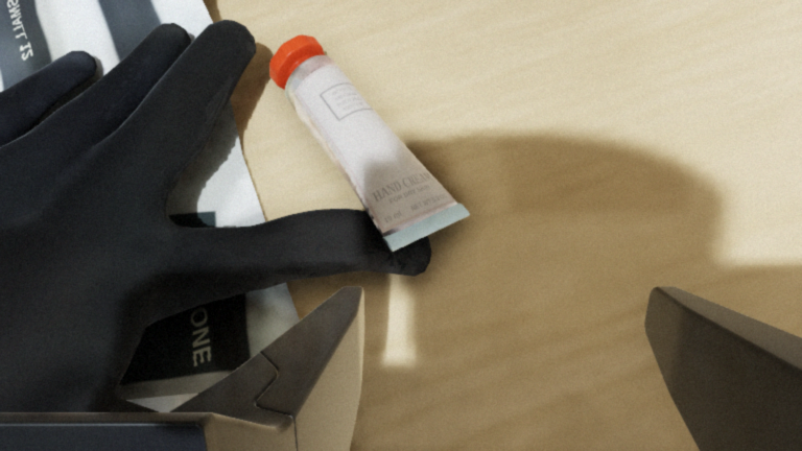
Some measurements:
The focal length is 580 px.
[request] Shift the hand to face point (x=59, y=104): how much over and up or down in mm?
[reply] Left 135 mm; up 26 mm
[request] Shift the hand to face point (x=446, y=128): how much over and up or down in mm?
[reply] Left 6 mm; up 18 mm
[request] Shift the hand to face point (x=547, y=136): how much over and up or down in mm?
[reply] Right 28 mm; up 16 mm
[request] Along the gripper's pointing direction, would point (x=446, y=128) lie beyond a 42 mm advance? Answer yes or no.
[reply] Yes
[request] What is the depth gap between the gripper fingertips and point (x=59, y=104), along the approach direction only in mm?
[reply] Roughly 90 mm
